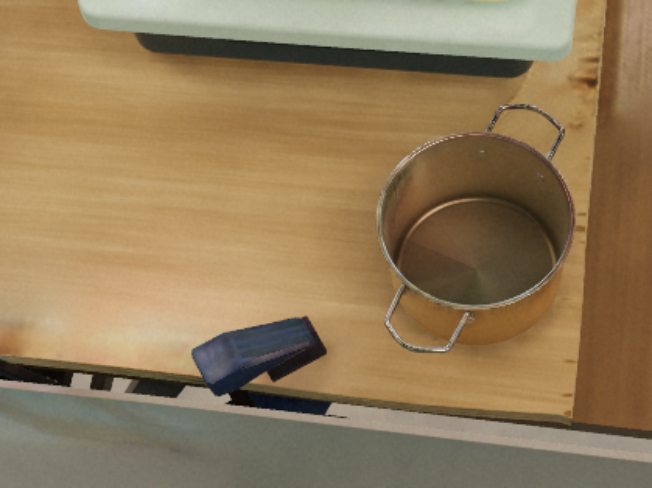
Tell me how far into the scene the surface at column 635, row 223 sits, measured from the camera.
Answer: 72.5 centimeters.
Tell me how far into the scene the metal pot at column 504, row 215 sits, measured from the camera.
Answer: 72.1 centimeters.
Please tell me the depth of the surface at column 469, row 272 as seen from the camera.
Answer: 70.9 centimeters.
